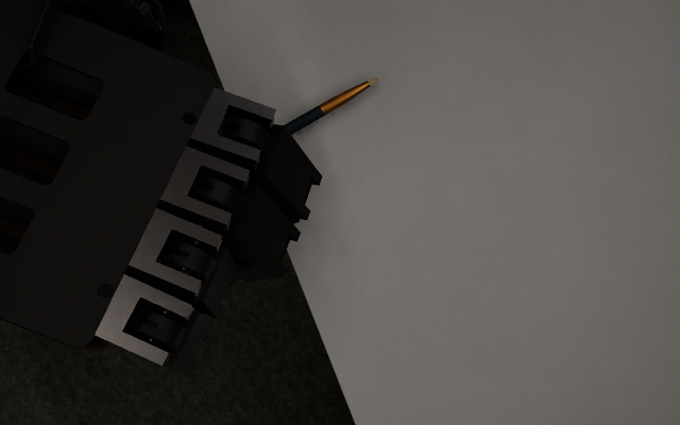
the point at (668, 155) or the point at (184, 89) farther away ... point at (668, 155)
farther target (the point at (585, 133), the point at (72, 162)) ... point at (585, 133)
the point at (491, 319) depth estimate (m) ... 0.42
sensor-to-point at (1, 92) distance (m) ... 0.27
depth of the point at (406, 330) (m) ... 0.41
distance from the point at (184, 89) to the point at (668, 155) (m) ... 0.32
